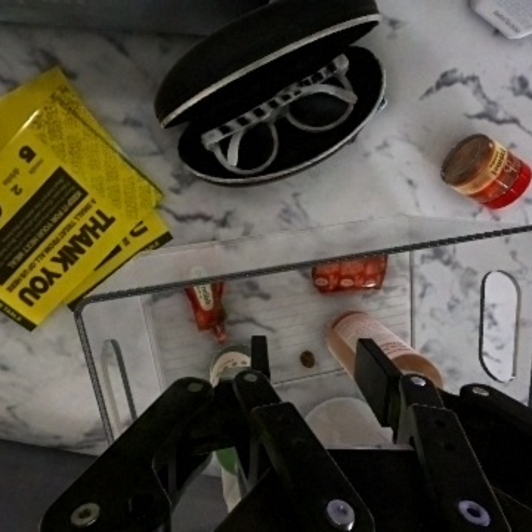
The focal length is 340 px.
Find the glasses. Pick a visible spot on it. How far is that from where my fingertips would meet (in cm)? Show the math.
Where the fingertips would meet: pixel (310, 354), depth ≈ 16.6 cm
Glasses: pixel (247, 138), depth ≈ 26.0 cm
Ahead = object depth − fingertip depth = 26.0 − 16.6 = 9.4 cm
Right of the fingertips ≈ -3.4 cm
Down from the fingertips ≈ -13.9 cm
Total distance = √(ahead² + right² + down²) = √(9.4² + (-3.4)² + (-13.9)²) = 17.1 cm
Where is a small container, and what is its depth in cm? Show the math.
Position in the image: (475, 176)
Edge pixels: (452, 149), (508, 189)
Apparent size = √((508 − 452)² + (189 − 149)²) = 69 px
Actual size ≈ 5.6 cm
Depth = focal length × actual size ÷ apparent size = 340 × 5.6 ÷ 69 = 27.6 cm
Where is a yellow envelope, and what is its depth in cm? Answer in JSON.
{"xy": [56, 175], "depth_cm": 25.3}
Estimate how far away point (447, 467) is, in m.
0.07
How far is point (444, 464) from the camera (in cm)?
7.5
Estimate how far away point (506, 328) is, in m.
0.36
